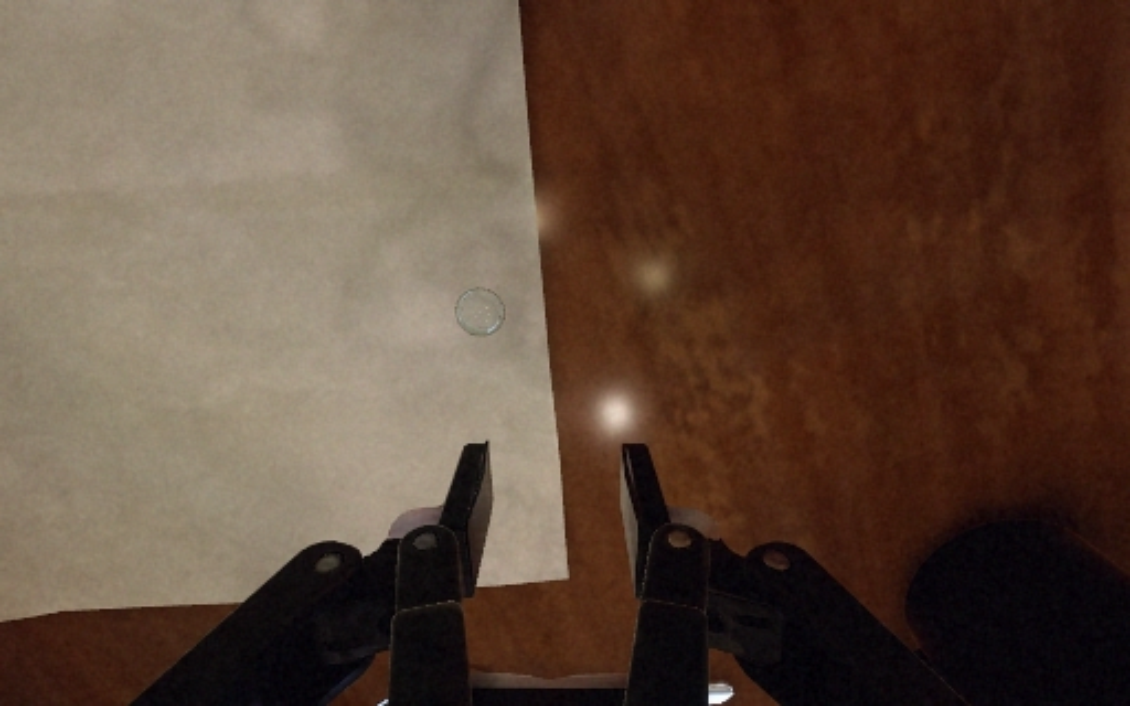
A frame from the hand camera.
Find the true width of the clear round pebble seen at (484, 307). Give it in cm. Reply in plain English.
The estimated width of the clear round pebble seen at (484, 307) is 1.8 cm.
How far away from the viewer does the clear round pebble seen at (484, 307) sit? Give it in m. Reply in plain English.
The camera is separated from the clear round pebble seen at (484, 307) by 0.190 m.
